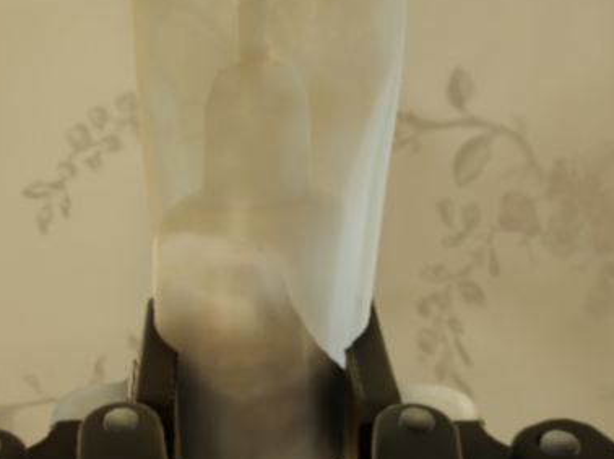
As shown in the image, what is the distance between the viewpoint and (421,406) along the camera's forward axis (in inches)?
5.07

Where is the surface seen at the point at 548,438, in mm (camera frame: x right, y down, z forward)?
(32, 28, 121)

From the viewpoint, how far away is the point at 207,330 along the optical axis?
5.49 inches

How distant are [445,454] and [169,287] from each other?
0.052 m

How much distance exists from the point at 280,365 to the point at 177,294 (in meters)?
0.020

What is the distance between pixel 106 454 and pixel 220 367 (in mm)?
29

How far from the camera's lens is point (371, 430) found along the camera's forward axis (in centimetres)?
13.3

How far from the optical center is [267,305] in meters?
0.138

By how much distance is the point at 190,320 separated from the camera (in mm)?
140

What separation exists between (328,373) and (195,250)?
1.23 inches

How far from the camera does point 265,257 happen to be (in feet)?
0.447

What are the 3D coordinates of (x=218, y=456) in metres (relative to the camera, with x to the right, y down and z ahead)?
(-0.015, 0.038, 0.145)

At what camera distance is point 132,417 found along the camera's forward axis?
122 millimetres

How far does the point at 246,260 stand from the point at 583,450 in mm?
55

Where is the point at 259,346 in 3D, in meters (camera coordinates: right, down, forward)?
(-0.008, 0.019, 0.139)

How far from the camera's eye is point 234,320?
13.8 centimetres

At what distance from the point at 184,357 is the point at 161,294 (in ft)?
0.037

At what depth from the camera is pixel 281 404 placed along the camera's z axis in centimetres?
14.2
